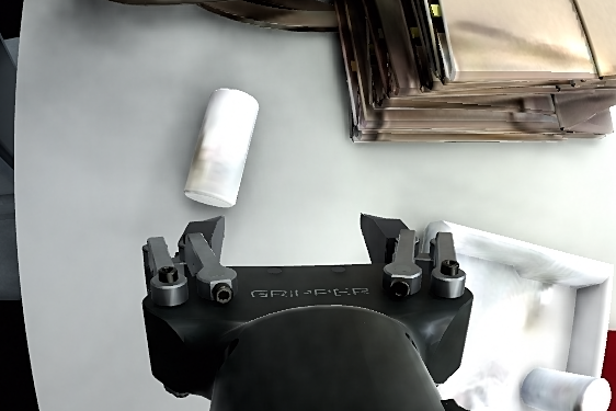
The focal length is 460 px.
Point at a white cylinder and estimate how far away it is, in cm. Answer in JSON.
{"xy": [228, 123], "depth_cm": 30.1}
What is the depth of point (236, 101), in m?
0.31
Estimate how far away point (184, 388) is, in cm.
10.8
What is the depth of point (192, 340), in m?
0.10
